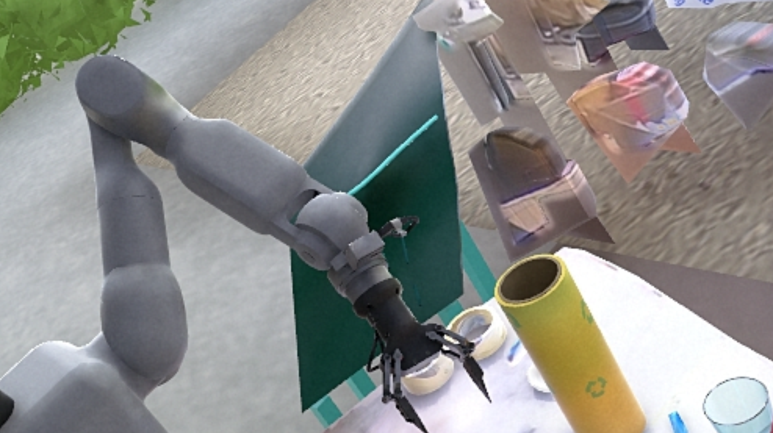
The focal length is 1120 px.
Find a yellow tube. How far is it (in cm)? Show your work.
Position in the image: (592, 397)
Edge pixels: (538, 373), (605, 337)
Span in the image = √((605 - 538)² + (373 - 337)²) = 76 px
Physical span ≈ 9.2 cm
Depth = focal length × physical span / span in the image = 1120 × 9.2 / 76 = 135.6 cm
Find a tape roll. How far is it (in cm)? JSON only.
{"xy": [463, 321], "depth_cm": 175.5}
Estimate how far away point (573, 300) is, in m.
1.308
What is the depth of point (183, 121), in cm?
148.8
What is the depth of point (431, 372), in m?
1.684
